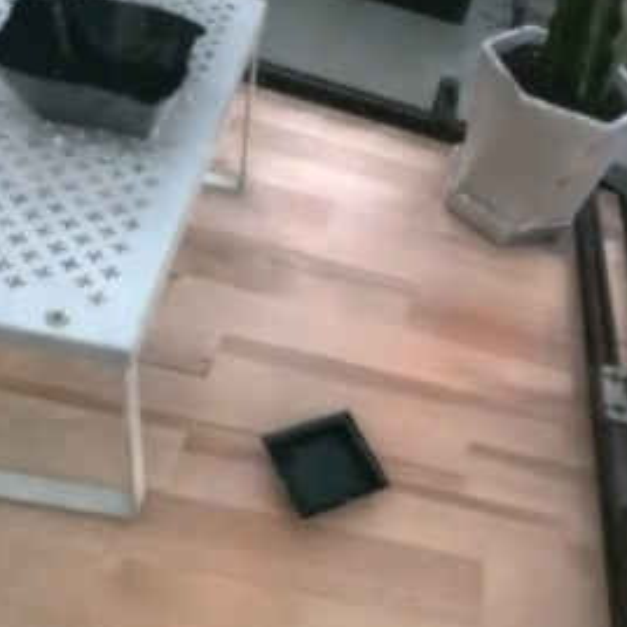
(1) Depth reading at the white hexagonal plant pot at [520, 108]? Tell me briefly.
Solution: Roughly 524 millimeters from the viewpoint.
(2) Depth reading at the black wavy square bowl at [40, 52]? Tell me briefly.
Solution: Roughly 388 millimeters from the viewpoint.
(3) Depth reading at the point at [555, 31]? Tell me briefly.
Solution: Roughly 534 millimeters from the viewpoint.
